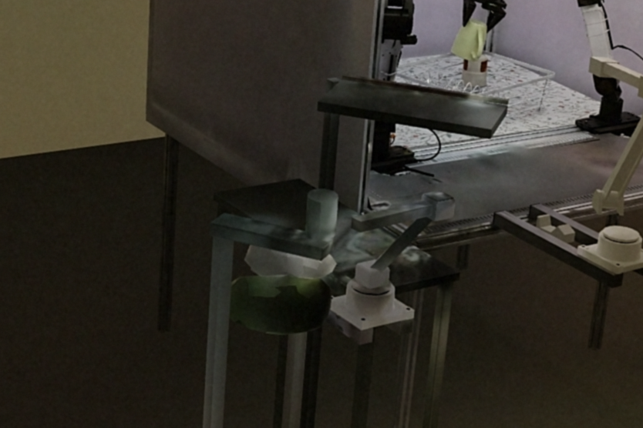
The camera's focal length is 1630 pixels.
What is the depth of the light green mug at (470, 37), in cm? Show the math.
True size ~ 11.7 cm
Edges: (463, 58), (478, 20)
Apparent size = sqrt((478 - 463)**2 + (58 - 20)**2) = 41 px
Depth = focal length * true size / apparent size = 1630 * 11.7 / 41 = 465.1 cm
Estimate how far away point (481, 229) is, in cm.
371.1
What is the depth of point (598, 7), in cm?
440.4
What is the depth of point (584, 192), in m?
4.005
